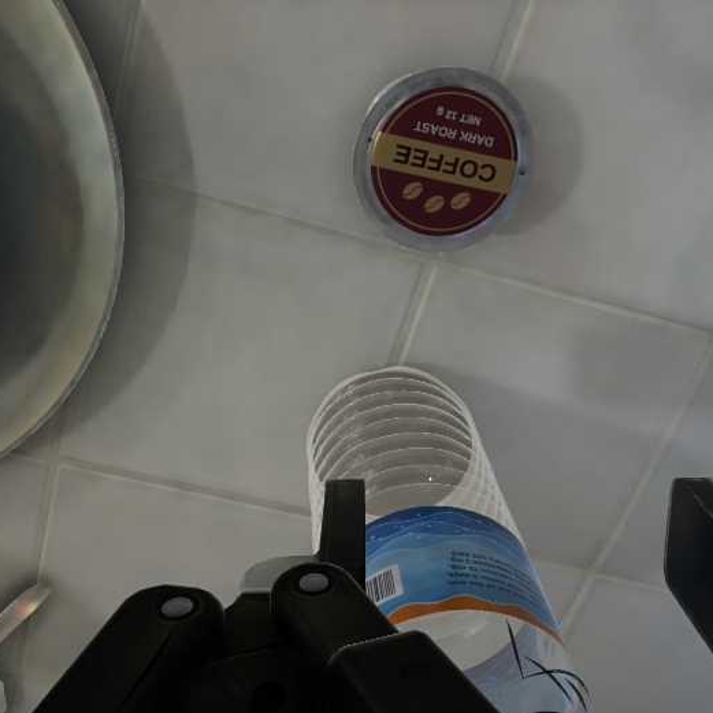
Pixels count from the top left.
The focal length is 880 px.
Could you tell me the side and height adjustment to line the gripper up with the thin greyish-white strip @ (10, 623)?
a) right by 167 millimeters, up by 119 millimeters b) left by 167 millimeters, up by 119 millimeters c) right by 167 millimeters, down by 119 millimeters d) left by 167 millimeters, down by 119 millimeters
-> d) left by 167 millimeters, down by 119 millimeters
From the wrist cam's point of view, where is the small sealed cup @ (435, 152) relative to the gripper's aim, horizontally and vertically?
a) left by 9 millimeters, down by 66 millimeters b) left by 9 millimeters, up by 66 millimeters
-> b) left by 9 millimeters, up by 66 millimeters
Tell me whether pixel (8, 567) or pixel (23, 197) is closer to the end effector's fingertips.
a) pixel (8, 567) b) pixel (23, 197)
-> b) pixel (23, 197)
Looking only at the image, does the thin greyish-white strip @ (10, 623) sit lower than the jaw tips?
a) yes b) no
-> a) yes
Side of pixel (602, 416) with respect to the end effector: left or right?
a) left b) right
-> b) right
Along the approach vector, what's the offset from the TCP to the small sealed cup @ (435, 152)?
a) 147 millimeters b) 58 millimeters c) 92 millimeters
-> c) 92 millimeters
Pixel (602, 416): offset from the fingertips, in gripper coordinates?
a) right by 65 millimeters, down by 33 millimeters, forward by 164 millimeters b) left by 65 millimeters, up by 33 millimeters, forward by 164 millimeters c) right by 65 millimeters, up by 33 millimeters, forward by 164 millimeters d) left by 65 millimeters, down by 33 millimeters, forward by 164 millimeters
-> a) right by 65 millimeters, down by 33 millimeters, forward by 164 millimeters
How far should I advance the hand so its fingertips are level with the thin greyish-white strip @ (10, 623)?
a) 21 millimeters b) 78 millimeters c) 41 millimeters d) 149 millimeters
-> d) 149 millimeters
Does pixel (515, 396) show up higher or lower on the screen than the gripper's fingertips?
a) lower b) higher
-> b) higher
